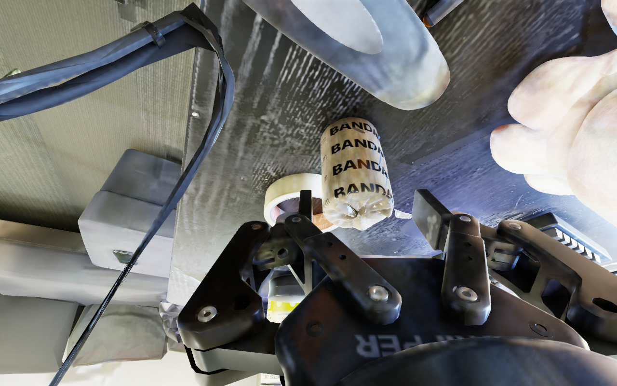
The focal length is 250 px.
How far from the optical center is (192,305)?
0.245 ft

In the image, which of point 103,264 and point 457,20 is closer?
point 457,20

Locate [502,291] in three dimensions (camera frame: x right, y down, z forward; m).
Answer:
(0.062, 0.031, 0.081)

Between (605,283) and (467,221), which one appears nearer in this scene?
(605,283)

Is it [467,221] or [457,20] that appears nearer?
[467,221]

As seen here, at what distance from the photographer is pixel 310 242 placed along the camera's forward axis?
0.096 metres

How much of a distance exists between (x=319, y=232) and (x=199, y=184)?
20.9cm

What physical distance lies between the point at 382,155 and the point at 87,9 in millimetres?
1060

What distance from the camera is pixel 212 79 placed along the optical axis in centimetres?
17.8

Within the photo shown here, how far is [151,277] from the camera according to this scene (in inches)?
62.64

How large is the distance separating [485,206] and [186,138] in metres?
0.345

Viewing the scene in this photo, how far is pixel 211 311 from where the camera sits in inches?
2.86

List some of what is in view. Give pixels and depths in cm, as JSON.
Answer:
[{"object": "pen", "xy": [432, 17], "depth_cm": 14.0}, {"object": "wrapped roll", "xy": [347, 158], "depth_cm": 17.4}]

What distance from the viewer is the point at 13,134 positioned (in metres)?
1.154

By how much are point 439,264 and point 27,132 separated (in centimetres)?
172.0

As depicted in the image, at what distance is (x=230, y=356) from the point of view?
0.072 metres

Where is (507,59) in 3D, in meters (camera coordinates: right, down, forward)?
(0.132, -0.088, 0.167)

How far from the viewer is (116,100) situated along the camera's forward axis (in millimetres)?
1010
